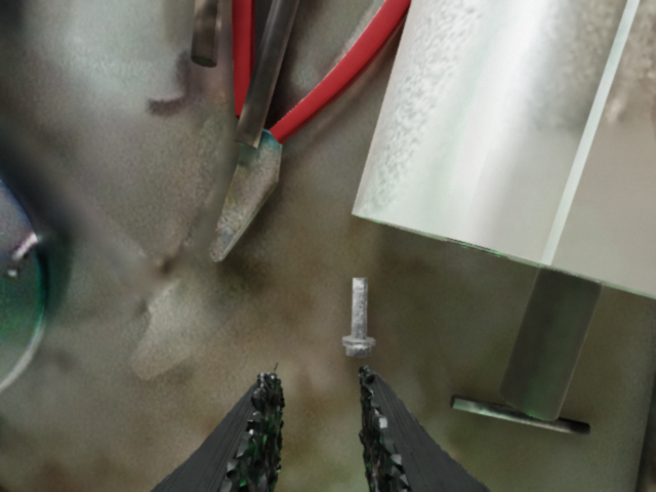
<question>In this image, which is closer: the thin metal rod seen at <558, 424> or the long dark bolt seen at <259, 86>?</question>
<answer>long dark bolt</answer>
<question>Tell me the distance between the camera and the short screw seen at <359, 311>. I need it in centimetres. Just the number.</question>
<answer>13.6</answer>
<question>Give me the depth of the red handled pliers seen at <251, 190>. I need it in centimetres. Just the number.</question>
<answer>13.3</answer>
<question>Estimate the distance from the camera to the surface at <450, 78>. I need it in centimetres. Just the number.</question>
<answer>7.2</answer>
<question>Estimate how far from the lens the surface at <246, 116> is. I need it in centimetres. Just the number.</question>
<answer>12.4</answer>
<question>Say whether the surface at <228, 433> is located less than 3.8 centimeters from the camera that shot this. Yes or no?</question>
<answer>No.</answer>
